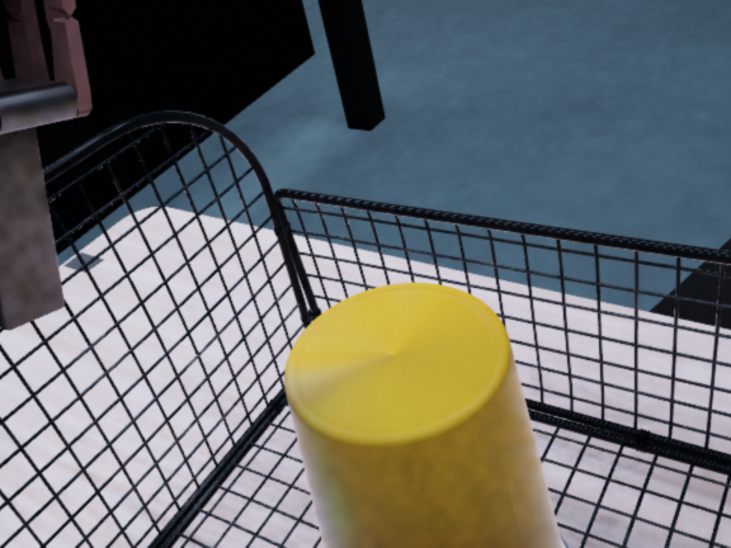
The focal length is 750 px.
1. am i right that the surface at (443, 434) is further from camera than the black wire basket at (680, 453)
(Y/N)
N.
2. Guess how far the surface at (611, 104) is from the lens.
~1971mm.
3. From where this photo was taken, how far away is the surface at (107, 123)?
~1561mm.
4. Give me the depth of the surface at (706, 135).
~1762mm.
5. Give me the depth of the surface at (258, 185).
~2012mm.
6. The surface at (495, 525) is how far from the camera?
~194mm.
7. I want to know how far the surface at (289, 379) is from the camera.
~195mm.
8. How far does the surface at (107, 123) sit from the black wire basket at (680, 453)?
~1485mm.
